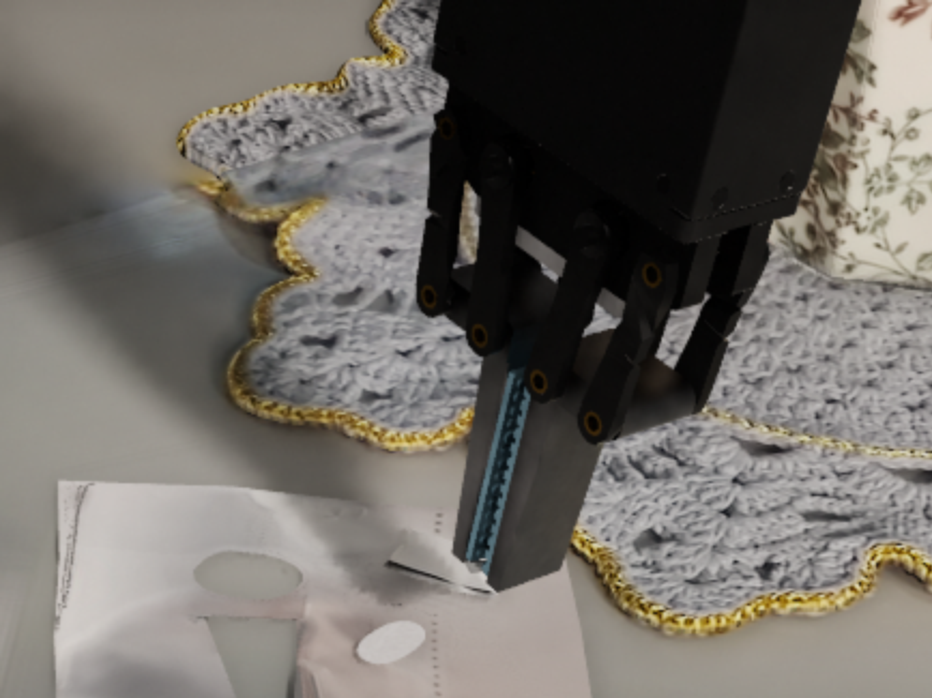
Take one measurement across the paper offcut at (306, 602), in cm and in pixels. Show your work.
True span ≈ 14.5 cm
Edge pixels: (58, 589), (577, 617)
Span in the image = √((577 - 58)² + (617 - 589)²) = 520 px
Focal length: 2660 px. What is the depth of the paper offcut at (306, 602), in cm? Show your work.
Distance = focal length · true span / span in the image = 2660 · 14.5 / 520 = 74.2 cm
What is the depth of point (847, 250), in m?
0.904
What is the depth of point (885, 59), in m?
0.849
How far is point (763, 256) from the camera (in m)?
0.636
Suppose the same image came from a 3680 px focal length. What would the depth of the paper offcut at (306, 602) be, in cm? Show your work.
Distance = focal length · true span / span in the image = 3680 · 14.5 / 520 = 102.6 cm
